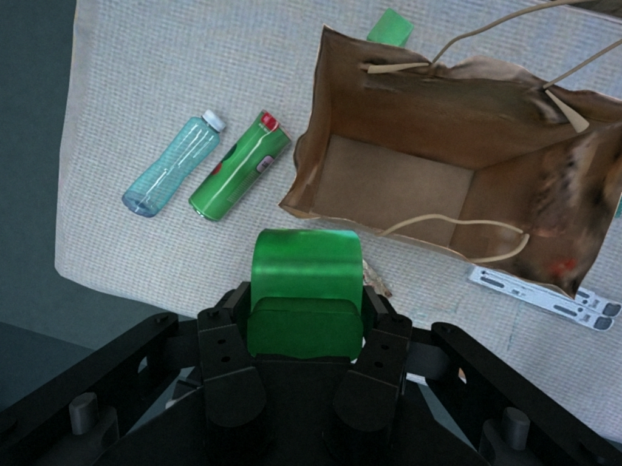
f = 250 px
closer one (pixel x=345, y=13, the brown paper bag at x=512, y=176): the brown paper bag at x=512, y=176
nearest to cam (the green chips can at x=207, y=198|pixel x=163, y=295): the green chips can at x=207, y=198
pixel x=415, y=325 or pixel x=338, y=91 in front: pixel x=338, y=91
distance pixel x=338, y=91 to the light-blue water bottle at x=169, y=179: 0.329 metres
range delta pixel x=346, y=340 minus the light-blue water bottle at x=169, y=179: -0.322 metres
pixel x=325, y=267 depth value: 0.139 metres
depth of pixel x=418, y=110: 0.310 metres
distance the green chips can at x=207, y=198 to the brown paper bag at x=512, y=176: 0.477 metres
